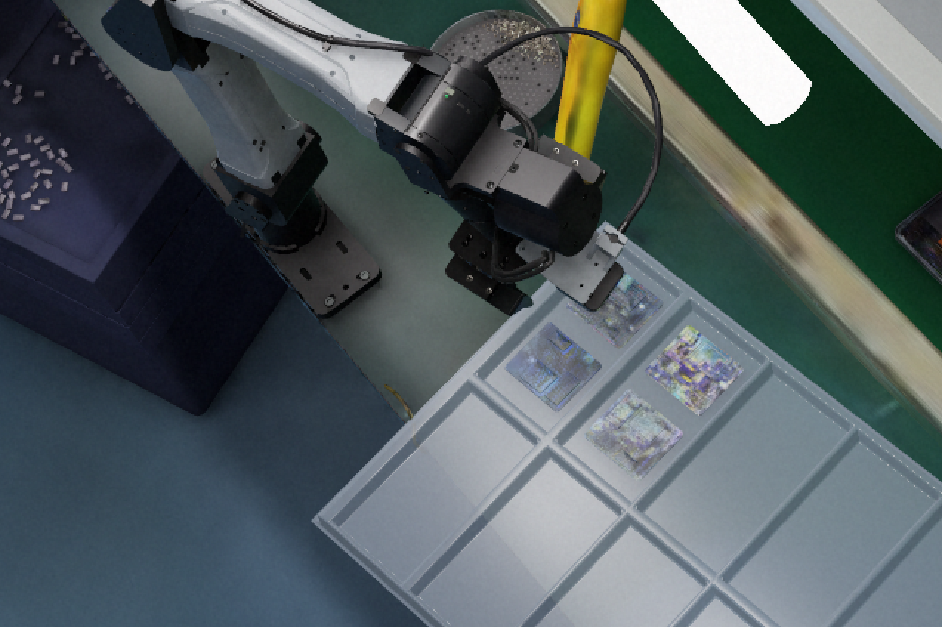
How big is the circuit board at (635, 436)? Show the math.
Physical size ≈ 6.6 cm
Edge pixels: (605, 411), (661, 458)
Size in the image = √((661 - 605)² + (458 - 411)²) = 73 px
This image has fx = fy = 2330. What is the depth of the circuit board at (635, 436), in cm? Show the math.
Depth = focal length × physical size / size in the image = 2330 × 6.6 / 73 = 210.7 cm
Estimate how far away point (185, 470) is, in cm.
294.7
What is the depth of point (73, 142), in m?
2.66
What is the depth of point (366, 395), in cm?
295.4
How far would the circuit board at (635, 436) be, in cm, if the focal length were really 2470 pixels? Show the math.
Depth = focal length × physical size / size in the image = 2470 × 6.6 / 73 = 223.3 cm
